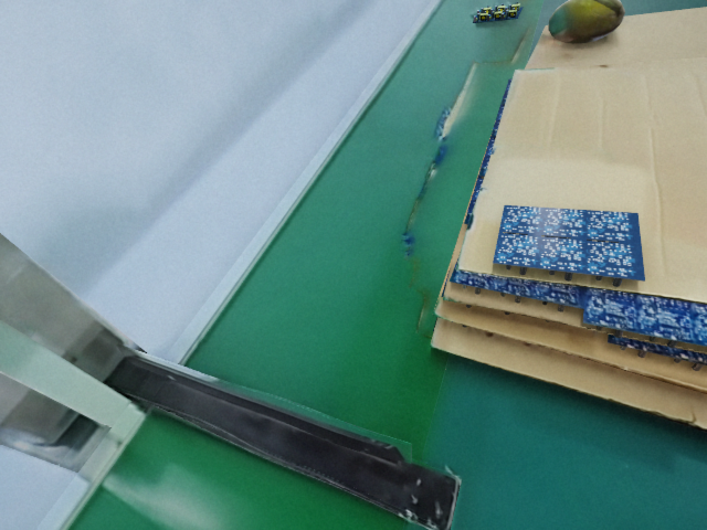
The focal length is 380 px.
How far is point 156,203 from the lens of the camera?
1.703 feet

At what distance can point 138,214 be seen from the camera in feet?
1.64

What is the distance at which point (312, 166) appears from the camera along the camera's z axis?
832 mm

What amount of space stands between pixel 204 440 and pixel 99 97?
424 mm

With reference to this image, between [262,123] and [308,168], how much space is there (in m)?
0.16

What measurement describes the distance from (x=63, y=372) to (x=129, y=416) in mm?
109

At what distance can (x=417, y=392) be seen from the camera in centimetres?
45.7

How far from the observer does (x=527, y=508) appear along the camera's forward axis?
359 millimetres

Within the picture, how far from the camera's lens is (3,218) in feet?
1.22

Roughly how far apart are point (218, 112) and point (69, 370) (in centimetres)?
40.8

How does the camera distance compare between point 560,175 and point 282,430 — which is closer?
point 282,430

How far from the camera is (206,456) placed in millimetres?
463

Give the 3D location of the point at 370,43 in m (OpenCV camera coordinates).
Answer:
(0.046, -0.597, 1.031)

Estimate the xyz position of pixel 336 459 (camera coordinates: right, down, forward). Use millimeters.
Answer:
(-19, 214, 420)

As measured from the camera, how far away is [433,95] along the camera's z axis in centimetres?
94.9

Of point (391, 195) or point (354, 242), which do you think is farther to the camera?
point (391, 195)

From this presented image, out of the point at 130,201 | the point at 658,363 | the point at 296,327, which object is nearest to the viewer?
the point at 658,363
